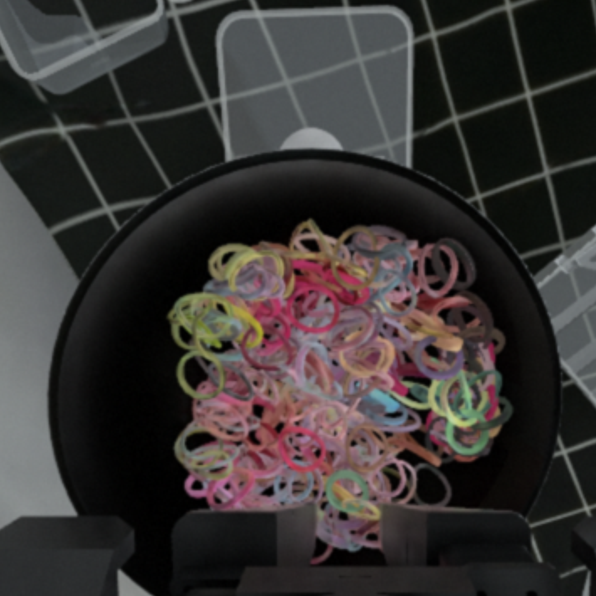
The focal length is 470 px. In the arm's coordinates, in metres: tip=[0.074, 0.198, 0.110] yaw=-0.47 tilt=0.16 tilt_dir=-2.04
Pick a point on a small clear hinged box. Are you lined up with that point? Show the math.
Small clear hinged box: pixel (46, 59)
Spot straight below the gripper: (347, 476)
Gap right in the image ≈ -0.123 m
Gap up in the image ≈ 0.183 m
Image right, in the arm's axes = (cos(yaw), sin(yaw)) = (cos(-0.47), sin(-0.47)) = (0.892, -0.453)
Image up, in the arm's axes = (-sin(yaw), cos(yaw)) = (0.453, 0.892)
Move = gap right × image right + gap up × image up = -0.123 × (0.892, -0.453) + 0.183 × (0.453, 0.892) = (-0.027, 0.219) m
Target = tip + move = (0.074, 0.198) + (-0.027, 0.219) = (0.047, 0.417) m
Length of the move = √((-0.027)² + 0.219²) = 0.221 m
Lined up (within 0.02 m)? 0.221 ≥ 0.02, so no
